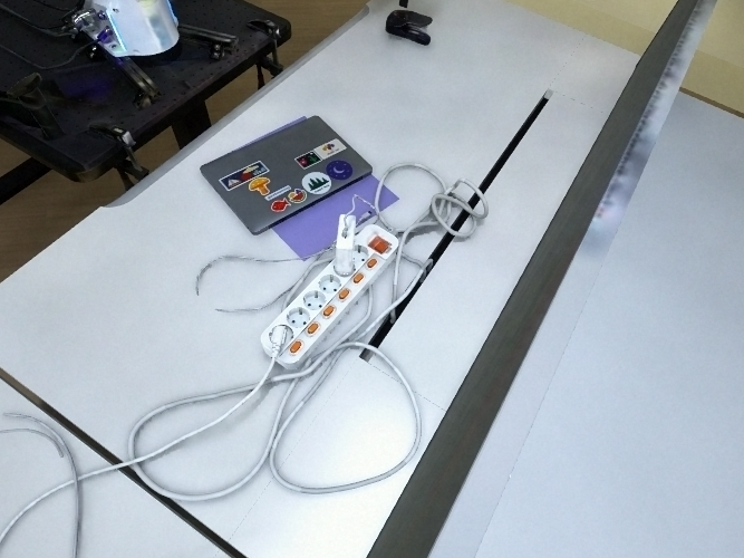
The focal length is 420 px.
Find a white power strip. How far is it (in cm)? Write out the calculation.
Pixel: (378, 246)
Opposite edges: (316, 277), (350, 308)
Size in the image = sqrt((350 - 316)^2 + (308 - 277)^2) = 46 px
Real size ≈ 7.9 cm
Depth = focal length * real size / size in the image = 420 * 7.9 / 46 = 72.1 cm
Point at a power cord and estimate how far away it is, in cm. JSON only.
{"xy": [150, 483], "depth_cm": 60.5}
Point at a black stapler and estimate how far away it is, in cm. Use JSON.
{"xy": [398, 28], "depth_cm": 117.0}
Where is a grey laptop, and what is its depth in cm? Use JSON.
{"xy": [308, 174], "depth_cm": 89.5}
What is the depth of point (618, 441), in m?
0.702
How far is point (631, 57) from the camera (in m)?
1.241
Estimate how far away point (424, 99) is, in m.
1.070
